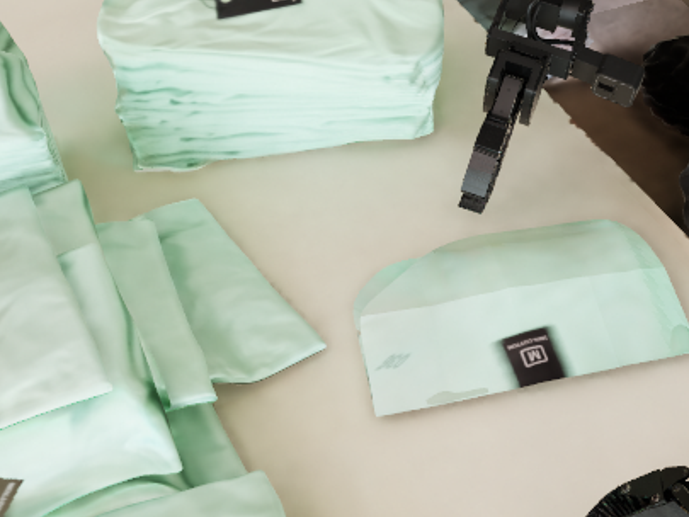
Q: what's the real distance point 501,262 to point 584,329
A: Approx. 0.111 m
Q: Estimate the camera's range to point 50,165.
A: Approx. 1.121 m
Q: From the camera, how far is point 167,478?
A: Approx. 0.951 m
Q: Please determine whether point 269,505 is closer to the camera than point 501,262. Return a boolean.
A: True
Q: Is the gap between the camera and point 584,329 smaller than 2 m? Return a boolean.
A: True
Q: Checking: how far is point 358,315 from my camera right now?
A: Approx. 1.104 m
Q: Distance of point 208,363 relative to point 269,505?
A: Approx. 0.192 m
